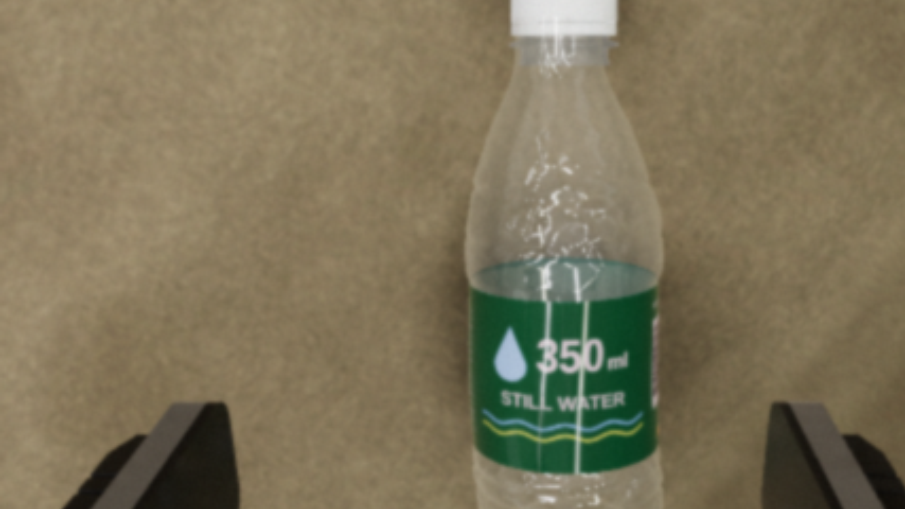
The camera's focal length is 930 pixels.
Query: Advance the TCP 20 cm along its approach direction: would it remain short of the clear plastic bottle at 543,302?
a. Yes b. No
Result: b
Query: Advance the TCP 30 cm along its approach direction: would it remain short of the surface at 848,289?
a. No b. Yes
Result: a
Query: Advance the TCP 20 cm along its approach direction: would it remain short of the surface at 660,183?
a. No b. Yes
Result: a
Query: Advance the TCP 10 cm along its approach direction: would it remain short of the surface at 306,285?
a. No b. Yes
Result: b
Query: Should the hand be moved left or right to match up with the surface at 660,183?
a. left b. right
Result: b
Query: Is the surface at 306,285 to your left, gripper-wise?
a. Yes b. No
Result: a
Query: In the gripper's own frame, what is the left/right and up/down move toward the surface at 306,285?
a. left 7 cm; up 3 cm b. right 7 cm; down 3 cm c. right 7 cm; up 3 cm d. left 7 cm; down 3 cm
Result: d
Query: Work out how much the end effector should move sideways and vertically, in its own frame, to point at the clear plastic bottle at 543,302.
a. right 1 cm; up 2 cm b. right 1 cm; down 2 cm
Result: b
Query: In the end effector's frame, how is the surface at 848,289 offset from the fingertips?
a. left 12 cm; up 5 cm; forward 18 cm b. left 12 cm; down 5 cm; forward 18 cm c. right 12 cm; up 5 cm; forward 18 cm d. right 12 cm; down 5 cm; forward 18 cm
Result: d
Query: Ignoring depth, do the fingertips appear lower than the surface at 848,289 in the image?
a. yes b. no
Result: a
